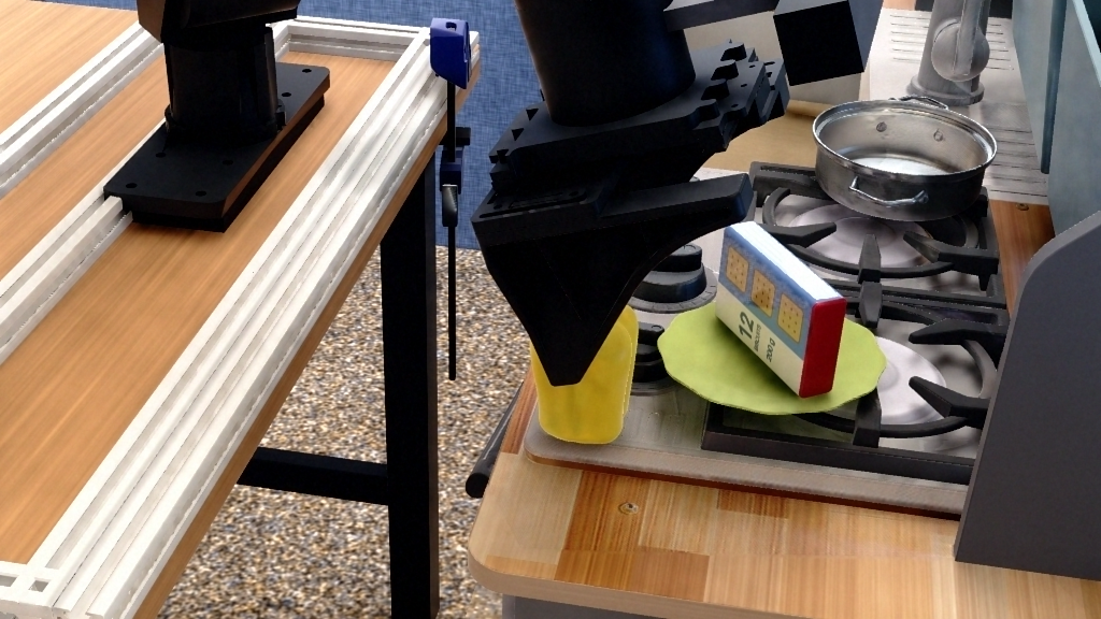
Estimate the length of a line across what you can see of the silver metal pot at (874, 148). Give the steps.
Physical size: about 9.6 cm
Edge pixels: (816, 164), (996, 153)
Size in the image = sqrt((996 - 816)^2 + (164 - 153)^2) = 180 px
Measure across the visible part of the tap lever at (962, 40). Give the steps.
Physical size: about 3.2 cm
Edge pixels: (933, 46), (984, 37)
Size in the image = sqrt((984 - 933)^2 + (46 - 37)^2) = 52 px
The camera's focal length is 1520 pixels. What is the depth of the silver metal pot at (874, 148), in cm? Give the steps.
Distance from the camera = focal length * physical size / size in the image = 1520 * 9.6 / 180 = 81.1 cm
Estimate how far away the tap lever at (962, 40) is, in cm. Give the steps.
Distance from the camera = focal length * physical size / size in the image = 1520 * 3.2 / 52 = 93.5 cm
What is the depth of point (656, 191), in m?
0.542
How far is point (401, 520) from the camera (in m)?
1.264
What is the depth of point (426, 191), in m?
1.109
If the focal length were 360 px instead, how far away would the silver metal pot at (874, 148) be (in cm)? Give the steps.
Distance from the camera = focal length * physical size / size in the image = 360 * 9.6 / 180 = 19.2 cm
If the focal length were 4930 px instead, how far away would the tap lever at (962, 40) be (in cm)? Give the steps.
Distance from the camera = focal length * physical size / size in the image = 4930 * 3.2 / 52 = 303.4 cm
